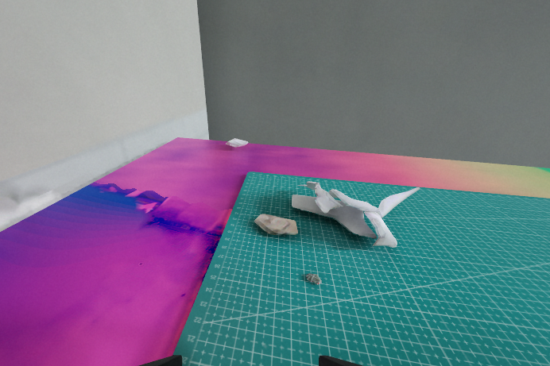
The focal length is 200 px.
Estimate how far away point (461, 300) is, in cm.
13.2
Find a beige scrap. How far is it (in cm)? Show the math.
Position in the image: (274, 222)
Opposite edges: (254, 221), (298, 230)
Span in the image = sqrt((298 - 254)**2 + (230 - 221)**2) = 45 px
Physical span ~ 4.0 cm
Depth = focal length * physical span / span in the image = 200 * 4.0 / 45 = 17.8 cm
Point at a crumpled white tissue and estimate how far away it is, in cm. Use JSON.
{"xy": [327, 203], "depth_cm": 17.5}
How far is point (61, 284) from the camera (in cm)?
14.3
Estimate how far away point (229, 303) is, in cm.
12.6
